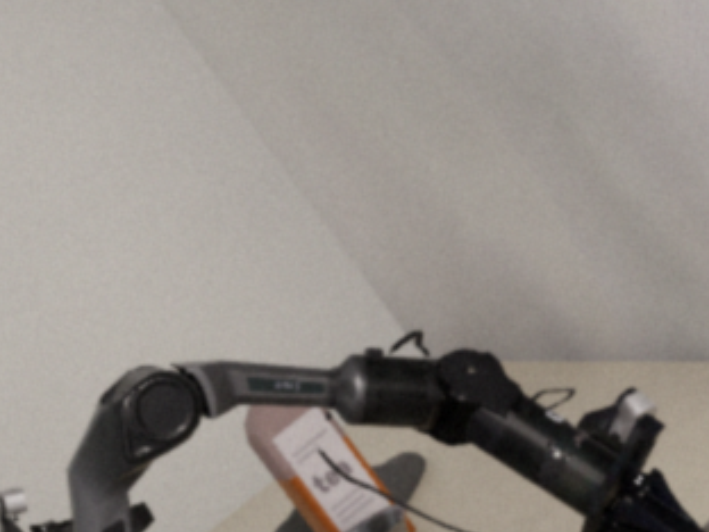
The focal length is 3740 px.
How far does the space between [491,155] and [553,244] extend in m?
0.115

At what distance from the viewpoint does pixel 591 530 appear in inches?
118.07

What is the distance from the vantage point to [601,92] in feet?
11.230

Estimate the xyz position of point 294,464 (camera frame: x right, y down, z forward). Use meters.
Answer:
(-0.062, 0.204, 3.853)

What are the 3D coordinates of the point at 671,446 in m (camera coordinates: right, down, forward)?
(0.295, 0.168, 3.480)

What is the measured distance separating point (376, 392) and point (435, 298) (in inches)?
61.82

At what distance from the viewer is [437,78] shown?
12.725 ft

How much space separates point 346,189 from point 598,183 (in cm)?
98.8

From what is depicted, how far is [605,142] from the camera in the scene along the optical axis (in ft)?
11.531

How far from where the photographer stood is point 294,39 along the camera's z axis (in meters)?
4.301

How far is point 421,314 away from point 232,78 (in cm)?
38.0

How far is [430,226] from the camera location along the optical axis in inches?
170.58

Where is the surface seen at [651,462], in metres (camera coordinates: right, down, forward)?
(0.276, 0.183, 3.478)

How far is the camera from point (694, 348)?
3.722 meters

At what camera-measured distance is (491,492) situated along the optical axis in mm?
3831

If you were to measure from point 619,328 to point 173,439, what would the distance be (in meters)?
1.063

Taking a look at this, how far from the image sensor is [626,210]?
360.6cm
